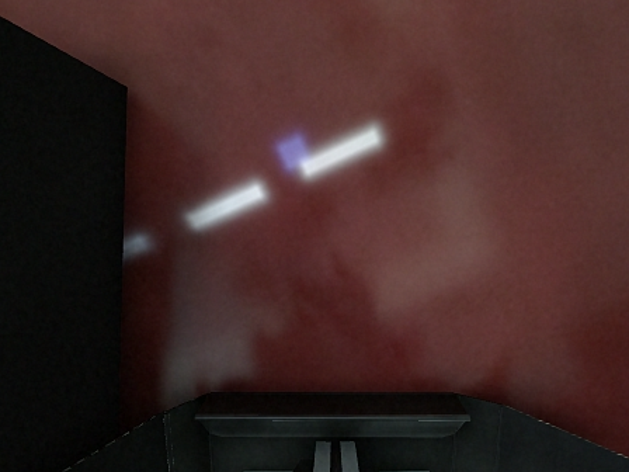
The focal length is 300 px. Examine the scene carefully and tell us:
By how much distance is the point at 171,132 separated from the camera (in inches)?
4.13

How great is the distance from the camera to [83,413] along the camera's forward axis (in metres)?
0.095

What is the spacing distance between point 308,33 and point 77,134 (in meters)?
0.073

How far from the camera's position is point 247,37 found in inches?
4.04

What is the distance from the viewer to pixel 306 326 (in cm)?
10.3

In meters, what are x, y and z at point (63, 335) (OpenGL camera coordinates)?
(-0.074, -0.031, -0.089)

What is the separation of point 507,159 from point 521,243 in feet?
0.094

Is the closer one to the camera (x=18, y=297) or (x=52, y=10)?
(x=18, y=297)

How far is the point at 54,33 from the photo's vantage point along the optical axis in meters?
0.107

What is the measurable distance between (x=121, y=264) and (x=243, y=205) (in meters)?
0.048

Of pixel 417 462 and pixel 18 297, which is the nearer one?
pixel 18 297

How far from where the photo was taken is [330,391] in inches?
4.06

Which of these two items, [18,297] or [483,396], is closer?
[18,297]

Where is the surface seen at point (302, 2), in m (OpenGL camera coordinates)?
(-0.003, 0.069, -0.101)

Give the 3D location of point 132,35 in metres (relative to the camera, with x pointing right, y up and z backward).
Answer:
(-0.056, 0.060, -0.105)

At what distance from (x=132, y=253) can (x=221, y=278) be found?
0.032 metres

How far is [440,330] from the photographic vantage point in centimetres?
10.0

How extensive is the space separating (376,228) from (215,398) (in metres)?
0.084

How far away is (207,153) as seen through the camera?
104mm

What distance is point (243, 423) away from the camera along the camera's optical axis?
0.313ft
